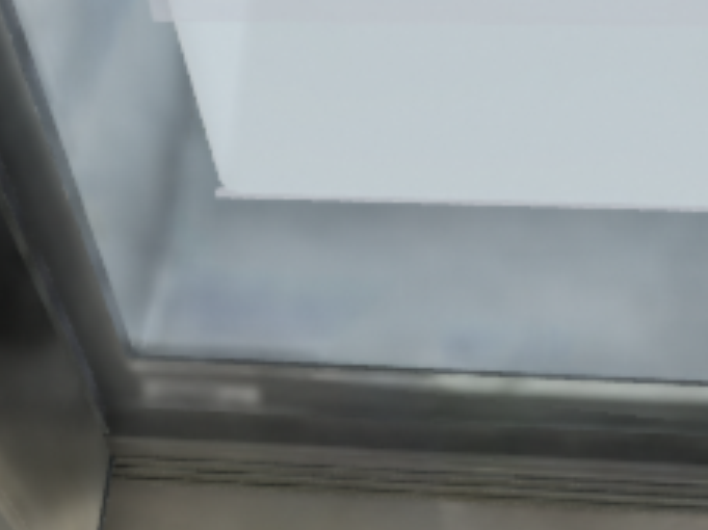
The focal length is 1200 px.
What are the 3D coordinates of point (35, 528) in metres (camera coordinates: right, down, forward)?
(-0.150, 0.124, 0.566)

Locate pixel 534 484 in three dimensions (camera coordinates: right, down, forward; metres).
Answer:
(0.103, 0.126, 0.712)

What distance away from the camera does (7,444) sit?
0.52m

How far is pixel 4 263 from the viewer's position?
50.0 cm

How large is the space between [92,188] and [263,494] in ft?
0.98

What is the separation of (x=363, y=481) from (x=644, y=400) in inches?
6.65

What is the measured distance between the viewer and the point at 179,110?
0.69 meters

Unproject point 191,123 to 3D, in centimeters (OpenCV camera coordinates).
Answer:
(-9.7, -8.5, 71.4)

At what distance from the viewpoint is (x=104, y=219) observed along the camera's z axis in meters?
0.55

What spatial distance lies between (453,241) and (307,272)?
0.08 metres

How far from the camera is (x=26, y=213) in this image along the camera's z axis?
20.93 inches

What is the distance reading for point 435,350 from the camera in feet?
2.11

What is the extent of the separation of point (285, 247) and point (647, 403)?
21.1 centimetres

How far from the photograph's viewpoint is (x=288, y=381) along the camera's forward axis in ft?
2.18

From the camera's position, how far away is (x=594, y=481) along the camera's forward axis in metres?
0.70

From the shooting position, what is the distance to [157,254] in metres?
0.66

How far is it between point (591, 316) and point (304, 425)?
0.17 metres
